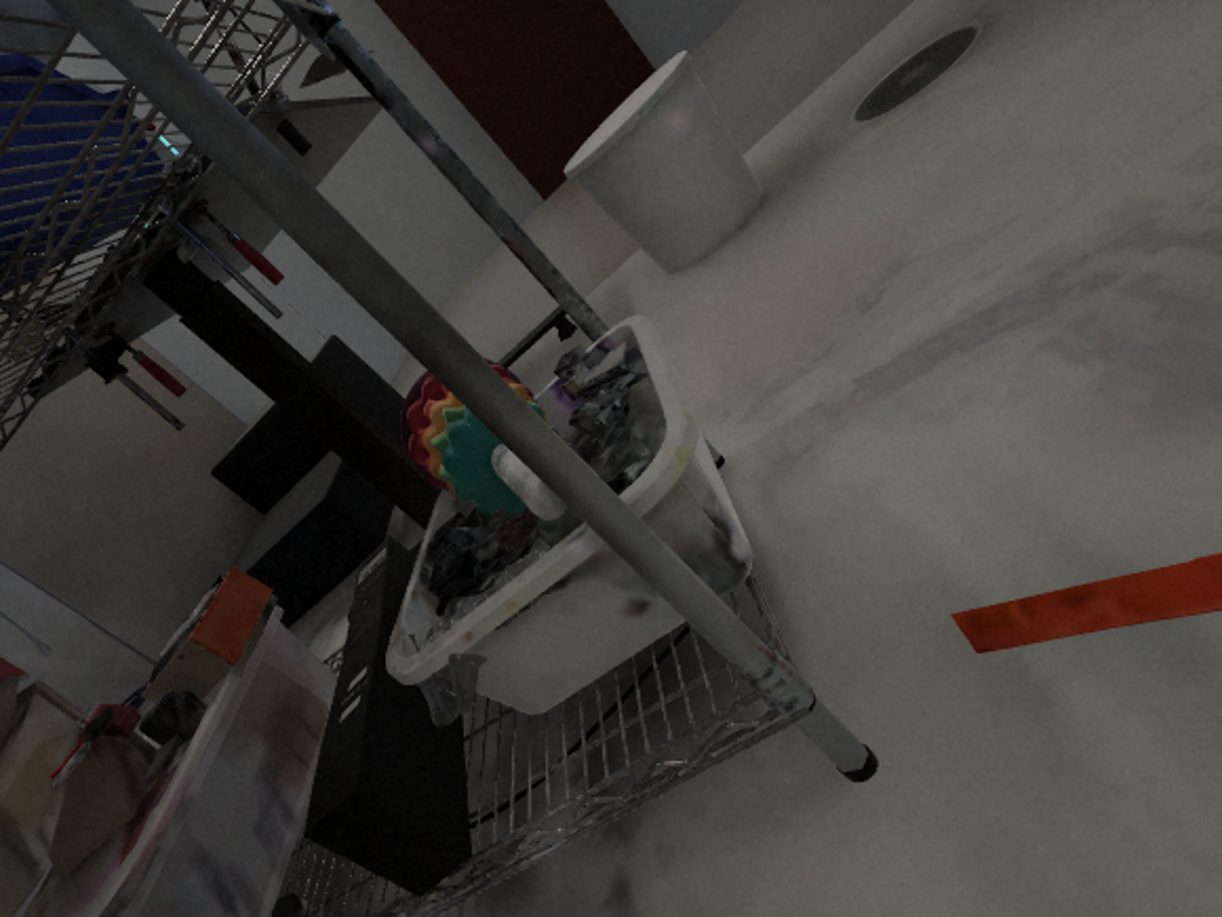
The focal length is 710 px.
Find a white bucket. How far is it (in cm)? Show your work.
Pixel: (662, 148)
Edges: (619, 106), (739, 226)
Size in pixels = sqrt((739 - 619)^2 + (226 - 106)^2) = 170 px
Actual size ≈ 36.8 cm
Distance = focal length * actual size / size in pixels = 710 * 36.8 / 170 = 153.7 cm
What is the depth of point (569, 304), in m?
0.85
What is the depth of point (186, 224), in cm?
100.7
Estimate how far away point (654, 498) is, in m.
0.48
